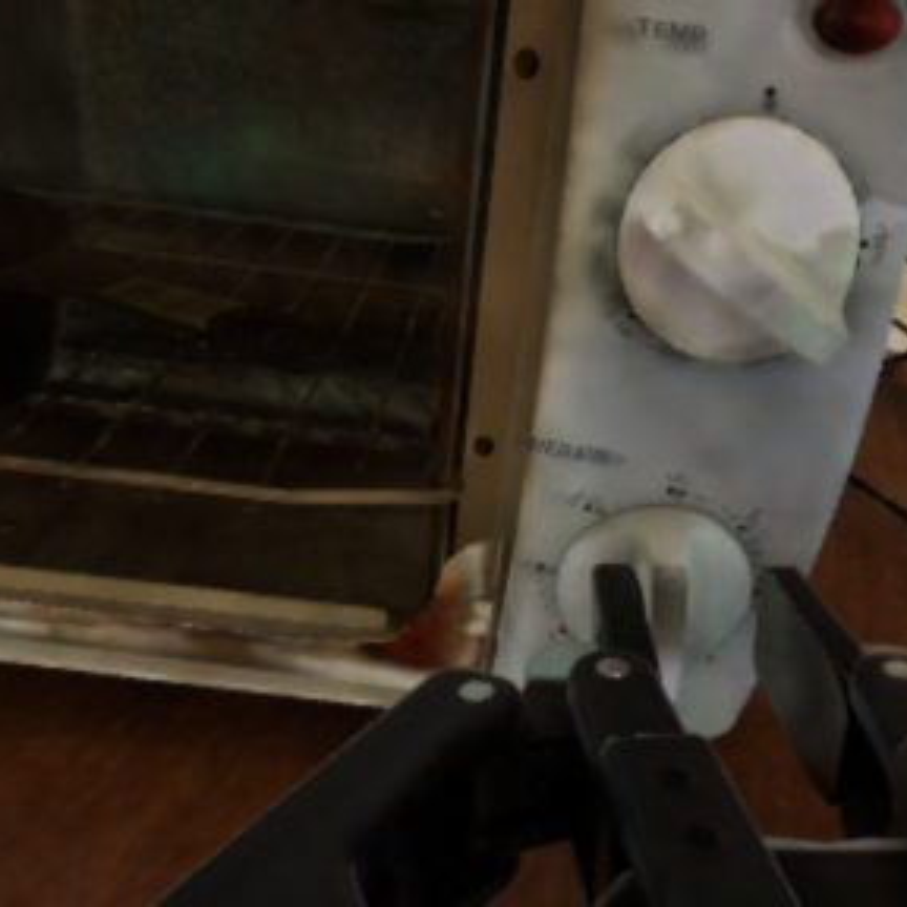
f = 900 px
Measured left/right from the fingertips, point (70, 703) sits 15 cm to the left.
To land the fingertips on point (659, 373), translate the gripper 1 cm to the left, 4 cm up and 1 cm forward.
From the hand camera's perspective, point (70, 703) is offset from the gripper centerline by 5 cm down.
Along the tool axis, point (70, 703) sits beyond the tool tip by 5 cm.
